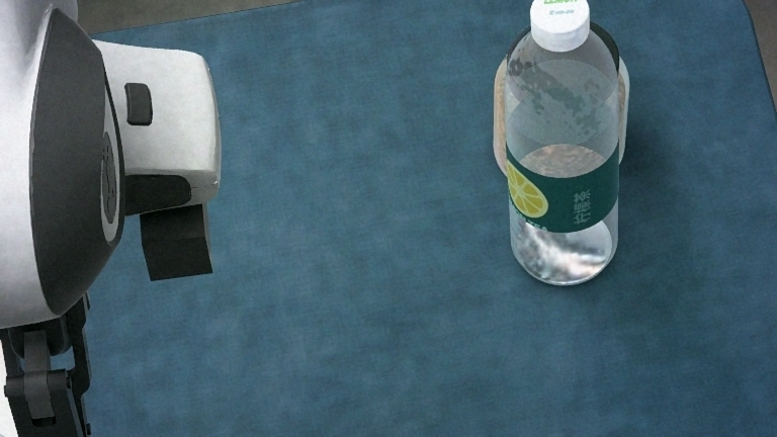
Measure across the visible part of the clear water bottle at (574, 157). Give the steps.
True span ≈ 6.3 cm
Opposite edges: (507, 157), (618, 157)
Span in the image = 618 - 507 = 111 px
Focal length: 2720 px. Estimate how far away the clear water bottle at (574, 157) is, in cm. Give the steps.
Distance from the camera = focal length * true span / span in the image = 2720 * 6.3 / 111 = 154.4 cm
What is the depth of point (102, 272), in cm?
162.6
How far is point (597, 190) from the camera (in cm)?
152.4
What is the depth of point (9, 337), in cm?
111.6
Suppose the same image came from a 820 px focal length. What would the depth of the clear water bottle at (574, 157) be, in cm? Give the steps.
Distance from the camera = focal length * true span / span in the image = 820 * 6.3 / 111 = 46.5 cm
